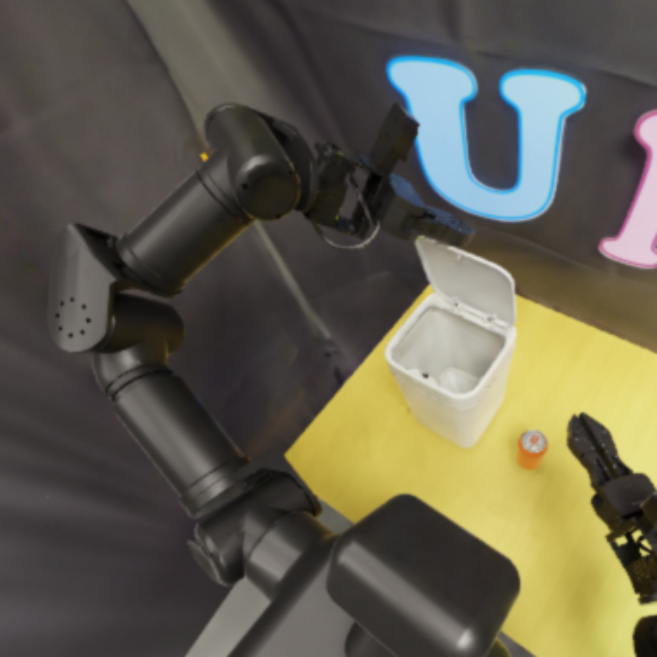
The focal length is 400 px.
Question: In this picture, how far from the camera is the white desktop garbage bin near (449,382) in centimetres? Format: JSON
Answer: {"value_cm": 103}

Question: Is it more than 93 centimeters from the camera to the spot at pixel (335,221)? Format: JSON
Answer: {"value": false}

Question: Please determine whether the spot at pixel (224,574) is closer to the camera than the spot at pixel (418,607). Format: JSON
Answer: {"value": false}

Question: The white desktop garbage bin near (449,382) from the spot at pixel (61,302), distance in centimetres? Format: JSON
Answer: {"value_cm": 79}

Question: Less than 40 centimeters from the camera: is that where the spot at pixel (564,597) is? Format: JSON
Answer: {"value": false}

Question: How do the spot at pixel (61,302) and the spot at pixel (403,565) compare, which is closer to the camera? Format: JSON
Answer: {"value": "spot at pixel (403,565)"}

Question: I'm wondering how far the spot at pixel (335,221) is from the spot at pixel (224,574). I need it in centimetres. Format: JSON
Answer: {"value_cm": 48}

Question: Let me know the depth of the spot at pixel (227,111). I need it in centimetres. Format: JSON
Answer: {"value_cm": 57}

